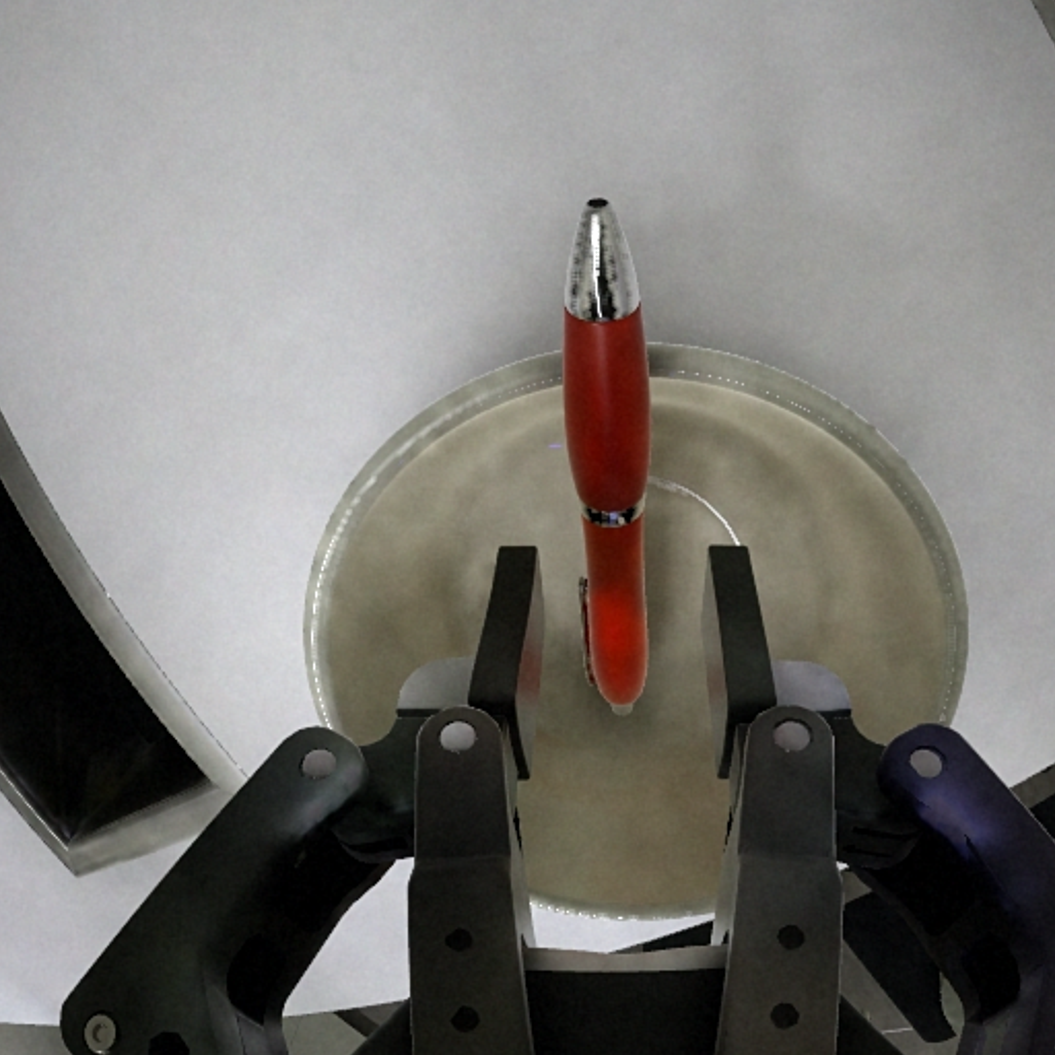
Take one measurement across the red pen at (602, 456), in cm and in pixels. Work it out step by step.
True size ~ 1.3 cm
Opposite edges: (568, 456), (650, 456)
Size in pixels = 650 - 568 = 82 px
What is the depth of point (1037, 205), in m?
0.155
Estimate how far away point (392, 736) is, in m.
0.096
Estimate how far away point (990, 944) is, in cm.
8.1
